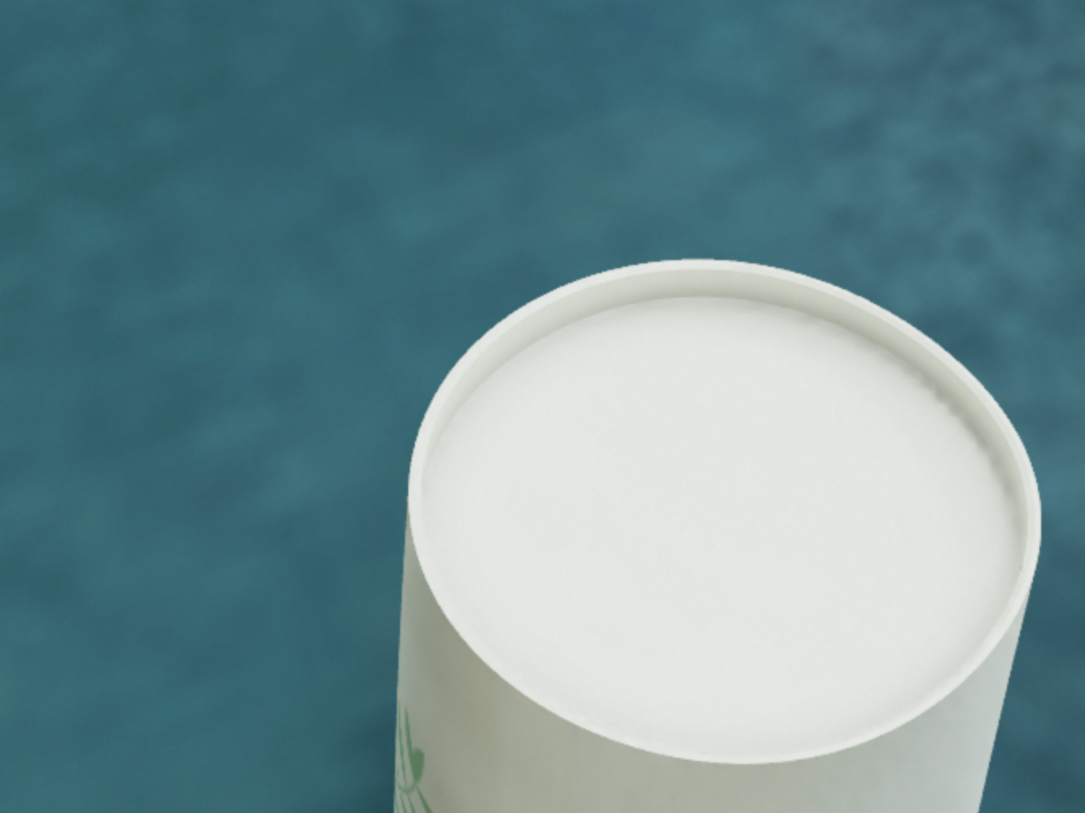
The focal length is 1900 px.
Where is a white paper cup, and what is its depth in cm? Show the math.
Pixel: (646, 652)
Edges: (400, 640), (1005, 695)
Size in pixels = √((1005 - 400)² + (695 - 640)²) = 607 px
Actual size ≈ 5.1 cm
Distance = focal length × actual size / size in pixels = 1900 × 5.1 / 607 = 16.0 cm
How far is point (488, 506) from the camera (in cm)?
16.3
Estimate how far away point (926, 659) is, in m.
0.153
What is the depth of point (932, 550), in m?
0.159
